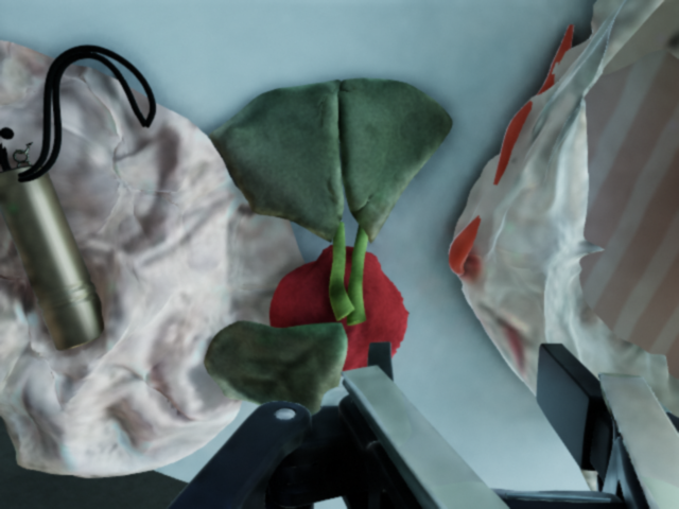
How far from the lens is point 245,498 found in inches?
3.50

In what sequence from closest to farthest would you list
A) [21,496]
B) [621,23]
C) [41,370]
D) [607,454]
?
1. [607,454]
2. [621,23]
3. [41,370]
4. [21,496]

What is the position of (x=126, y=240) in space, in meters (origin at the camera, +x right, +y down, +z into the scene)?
(-0.110, -0.007, 0.254)

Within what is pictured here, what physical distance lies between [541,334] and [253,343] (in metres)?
0.180

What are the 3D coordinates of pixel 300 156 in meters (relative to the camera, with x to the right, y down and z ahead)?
(-0.020, -0.052, 0.259)

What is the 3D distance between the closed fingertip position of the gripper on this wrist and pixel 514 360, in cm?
19.1

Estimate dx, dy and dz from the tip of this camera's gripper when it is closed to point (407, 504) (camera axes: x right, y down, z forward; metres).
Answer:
(-0.030, 0.003, -0.085)

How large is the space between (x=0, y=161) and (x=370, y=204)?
7.19 inches

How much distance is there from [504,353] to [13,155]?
1.029 feet

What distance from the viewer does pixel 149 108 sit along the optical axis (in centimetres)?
25.1

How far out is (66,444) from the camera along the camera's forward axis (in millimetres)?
246

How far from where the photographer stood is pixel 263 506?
9.6 cm

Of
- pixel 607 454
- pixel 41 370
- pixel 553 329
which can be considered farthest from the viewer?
pixel 553 329

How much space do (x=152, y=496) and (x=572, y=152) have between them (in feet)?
4.754

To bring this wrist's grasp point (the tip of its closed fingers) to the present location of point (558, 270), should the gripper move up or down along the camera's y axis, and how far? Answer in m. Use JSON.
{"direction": "up", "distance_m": 0.028}

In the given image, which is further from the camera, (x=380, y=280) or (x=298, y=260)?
(x=298, y=260)

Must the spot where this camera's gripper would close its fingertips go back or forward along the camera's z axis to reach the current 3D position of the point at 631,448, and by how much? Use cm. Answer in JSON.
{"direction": "back", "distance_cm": 8.0}

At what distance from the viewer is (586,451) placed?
12.6 centimetres

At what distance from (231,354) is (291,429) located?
158 mm

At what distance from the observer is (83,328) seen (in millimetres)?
238

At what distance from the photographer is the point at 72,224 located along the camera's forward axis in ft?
0.822

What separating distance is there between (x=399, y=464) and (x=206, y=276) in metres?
0.199

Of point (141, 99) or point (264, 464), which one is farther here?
point (141, 99)

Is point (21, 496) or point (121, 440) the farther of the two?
point (21, 496)

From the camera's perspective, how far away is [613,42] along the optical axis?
213mm

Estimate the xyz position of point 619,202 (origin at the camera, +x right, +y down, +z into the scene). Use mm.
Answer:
(185, -35, 325)

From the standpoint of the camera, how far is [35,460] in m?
0.257
